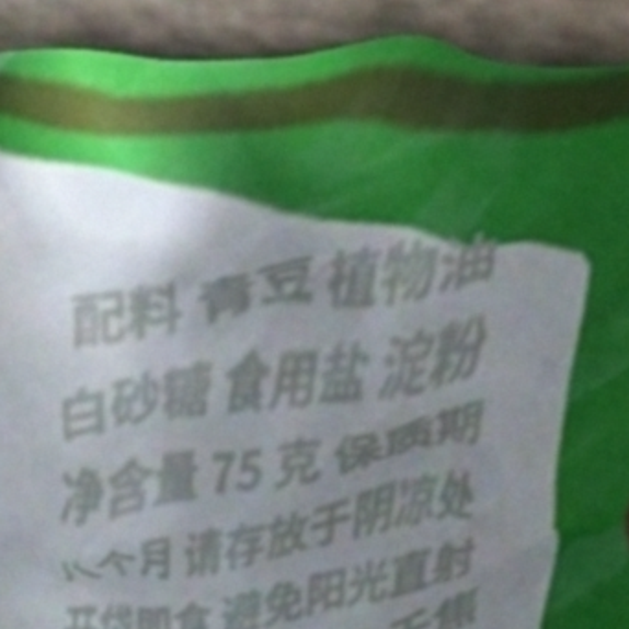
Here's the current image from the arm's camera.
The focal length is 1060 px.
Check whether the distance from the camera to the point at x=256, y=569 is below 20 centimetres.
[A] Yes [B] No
A
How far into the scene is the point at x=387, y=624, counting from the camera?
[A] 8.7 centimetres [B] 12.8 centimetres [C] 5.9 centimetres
B
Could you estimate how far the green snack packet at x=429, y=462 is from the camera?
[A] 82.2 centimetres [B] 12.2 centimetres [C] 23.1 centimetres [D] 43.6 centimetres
B
